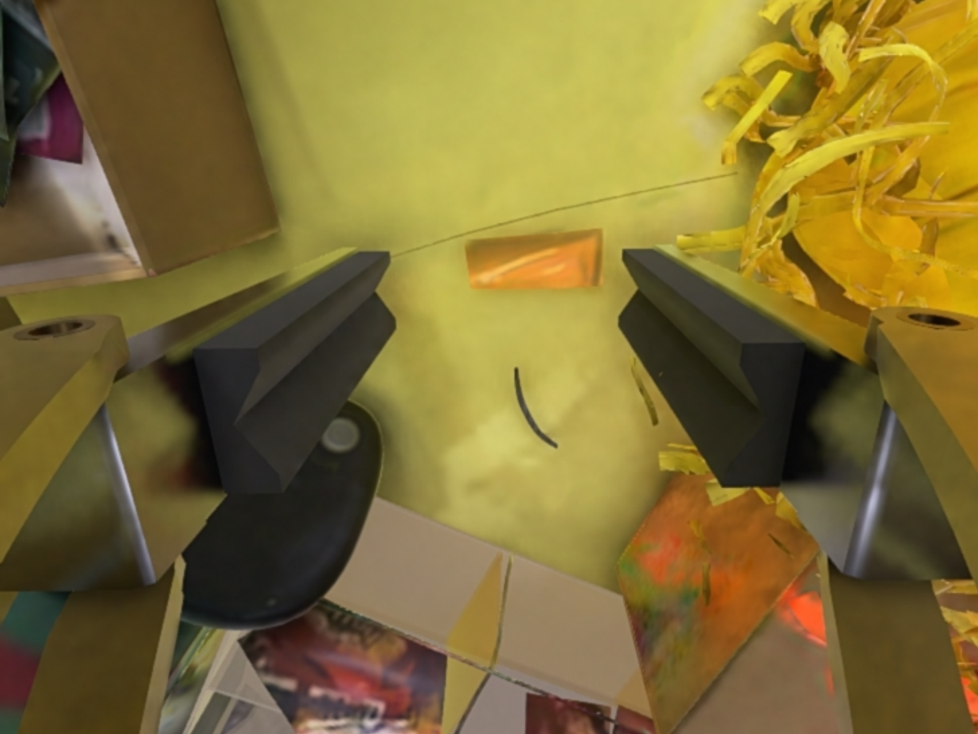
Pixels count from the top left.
Q1. To point directly at pixel (x=87, y=152), which way does the arm need to shift in the wrist camera view, upward or downward?
A1. up

Q2. Please give the horizontal and the vertical move that line up the jaws with the small orange block near (x=493, y=270). (Unit: millimetres)
A2. 4 millimetres left; 1 millimetre up

Q3. Sideways distance, fingertips to pixel (x=476, y=262) in millimetres?
A3. 9 millimetres left

Q4. how much left or right till im lined up with pixel (x=87, y=152)
(Unit: millimetres)
A4. 111 millimetres left

Q5. Along the gripper's axis, how far is the small orange block near (x=493, y=270) ahead of the jaws in millimetres?
A5. 13 millimetres

